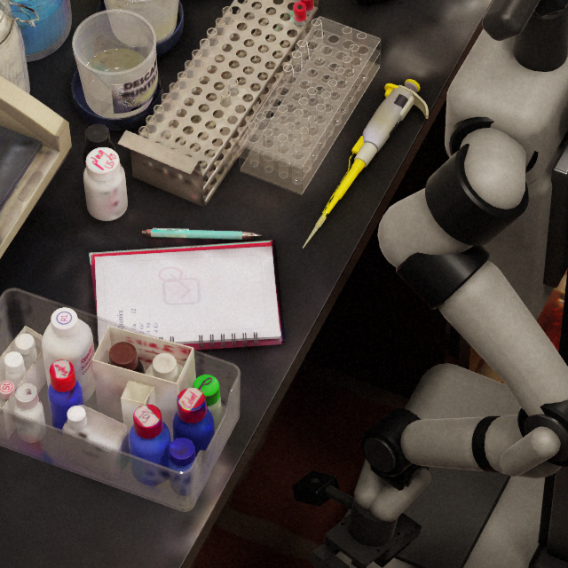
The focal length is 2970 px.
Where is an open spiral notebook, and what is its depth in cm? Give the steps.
Location: (174, 299)
Endpoints: (95, 304), (280, 291)
Size in pixels = √((280 − 95)² + (304 − 291)²) = 185 px
Real size ≈ 21.1 cm
Distance from the camera = focal length × real size / size in pixels = 2970 × 21.1 / 185 = 338.7 cm
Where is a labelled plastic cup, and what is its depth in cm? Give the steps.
Location: (110, 53)
Endpoints: (77, 65), (156, 61)
Size in pixels = √((156 − 77)² + (65 − 61)²) = 79 px
Real size ≈ 9.4 cm
Distance from the camera = focal length × real size / size in pixels = 2970 × 9.4 / 79 = 353.4 cm
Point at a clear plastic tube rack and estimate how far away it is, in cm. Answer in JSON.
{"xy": [287, 169], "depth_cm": 344.5}
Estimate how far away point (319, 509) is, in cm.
428.4
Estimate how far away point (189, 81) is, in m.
3.499
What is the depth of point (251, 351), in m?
3.352
